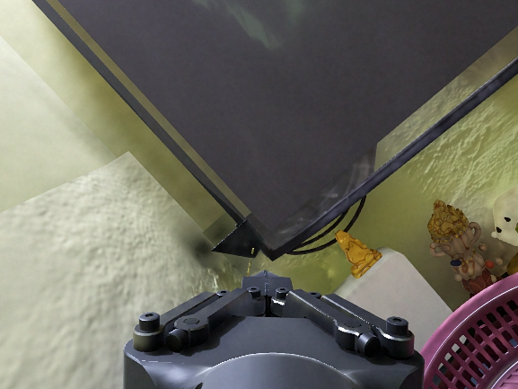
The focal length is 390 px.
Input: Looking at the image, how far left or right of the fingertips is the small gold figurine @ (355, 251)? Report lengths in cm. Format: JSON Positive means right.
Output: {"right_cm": 12.3}
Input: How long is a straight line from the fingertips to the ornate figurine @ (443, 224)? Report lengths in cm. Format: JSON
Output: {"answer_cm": 38.2}
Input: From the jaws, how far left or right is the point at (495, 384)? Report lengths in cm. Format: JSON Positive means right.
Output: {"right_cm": 22.5}
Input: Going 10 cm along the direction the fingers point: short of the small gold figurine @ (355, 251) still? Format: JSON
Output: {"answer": true}
